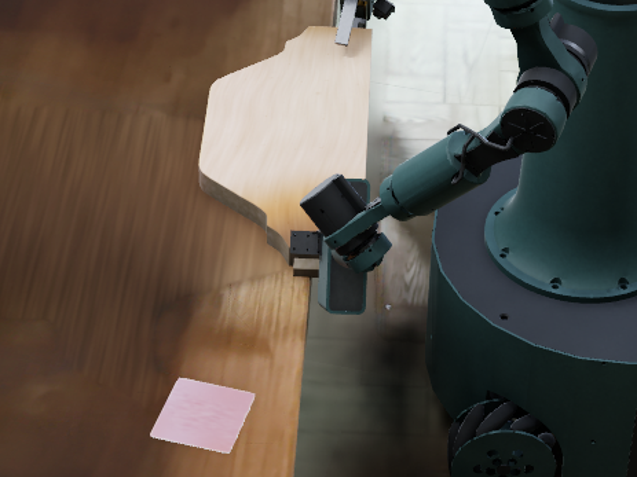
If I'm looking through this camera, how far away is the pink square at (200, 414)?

2.25 meters or so.

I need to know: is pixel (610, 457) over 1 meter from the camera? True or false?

true

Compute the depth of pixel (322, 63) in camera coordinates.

Roughly 2.73 meters.

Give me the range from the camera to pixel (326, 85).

Pixel (326, 85) sits about 2.69 meters away.

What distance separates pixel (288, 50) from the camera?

Looks like 2.76 meters.

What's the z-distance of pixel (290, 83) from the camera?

2.70 meters, roughly.

